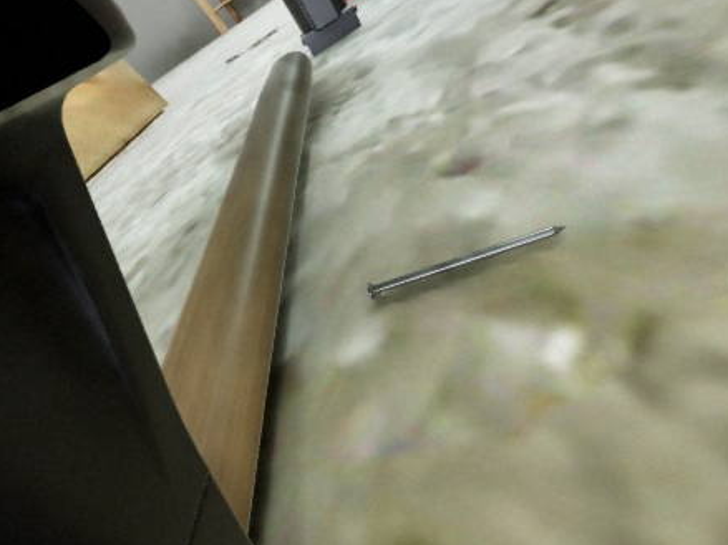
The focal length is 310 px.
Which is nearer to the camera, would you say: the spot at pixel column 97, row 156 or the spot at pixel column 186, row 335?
spot at pixel column 186, row 335
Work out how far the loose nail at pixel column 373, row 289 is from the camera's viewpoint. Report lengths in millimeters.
82
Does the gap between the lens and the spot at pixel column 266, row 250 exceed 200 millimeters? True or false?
false
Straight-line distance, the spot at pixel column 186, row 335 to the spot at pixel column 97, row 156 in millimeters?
650
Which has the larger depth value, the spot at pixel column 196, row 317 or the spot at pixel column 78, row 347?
spot at pixel column 196, row 317
